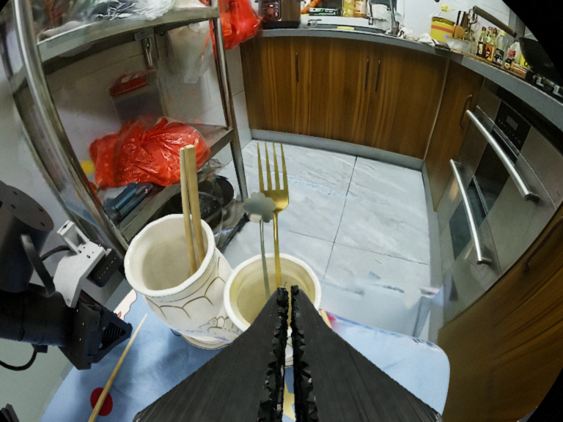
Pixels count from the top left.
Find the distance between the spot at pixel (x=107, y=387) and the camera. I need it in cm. I'd say 19.3 cm.
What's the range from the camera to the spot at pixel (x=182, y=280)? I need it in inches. Looks like 10.6 in.
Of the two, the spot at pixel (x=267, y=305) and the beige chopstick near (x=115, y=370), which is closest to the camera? The spot at pixel (x=267, y=305), by the look of it.
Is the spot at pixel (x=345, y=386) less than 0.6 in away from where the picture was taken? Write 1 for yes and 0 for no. 0
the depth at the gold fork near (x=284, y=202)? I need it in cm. It's about 21.4 cm away.
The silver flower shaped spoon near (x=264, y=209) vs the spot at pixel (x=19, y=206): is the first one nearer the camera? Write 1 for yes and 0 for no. 0
